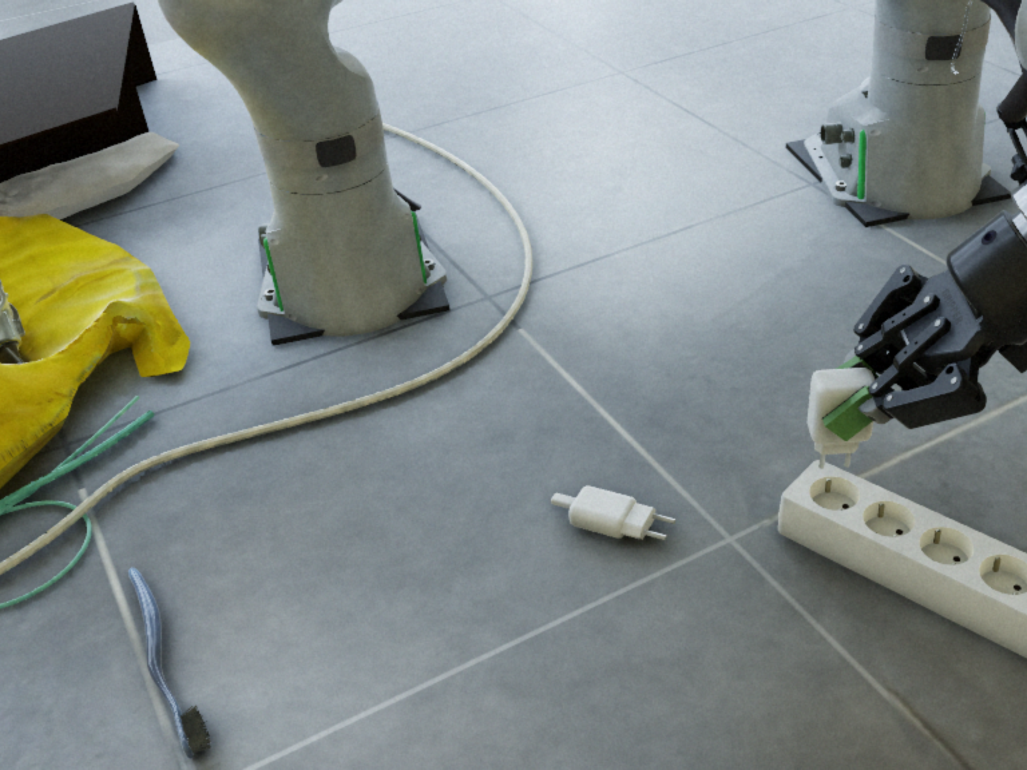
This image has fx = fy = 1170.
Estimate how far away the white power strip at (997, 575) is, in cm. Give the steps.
Real size ≈ 6.4 cm
Edge pixels: (970, 630), (1012, 546)
Size in the image = sqrt((1012 - 970)^2 + (630 - 546)^2) = 94 px
Distance from the camera = focal length * real size / size in the image = 1170 * 6.4 / 94 = 79.7 cm
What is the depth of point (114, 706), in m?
0.772
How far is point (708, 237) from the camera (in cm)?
122.0
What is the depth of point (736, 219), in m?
1.246
